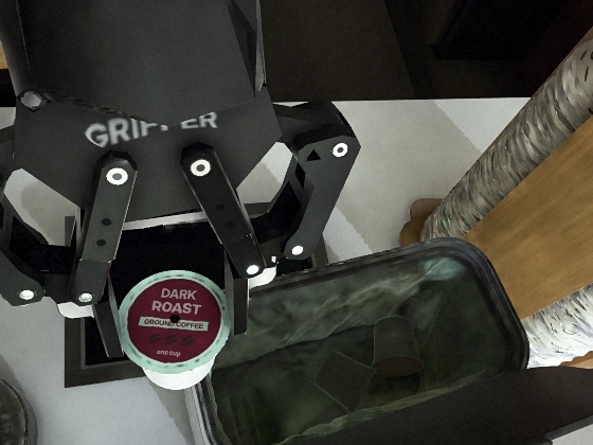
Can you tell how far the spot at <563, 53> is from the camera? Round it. 1.80 m
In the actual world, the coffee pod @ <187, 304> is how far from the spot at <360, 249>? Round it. 0.43 m
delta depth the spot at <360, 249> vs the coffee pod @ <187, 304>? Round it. 0.41 m
